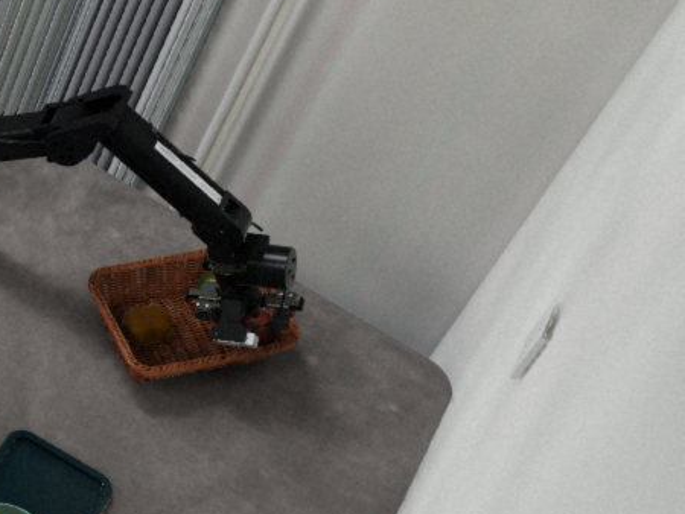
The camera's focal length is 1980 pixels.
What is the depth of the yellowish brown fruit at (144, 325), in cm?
282.9
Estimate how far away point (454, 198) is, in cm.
357.4
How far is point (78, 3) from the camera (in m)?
3.88
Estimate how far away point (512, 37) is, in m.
3.31
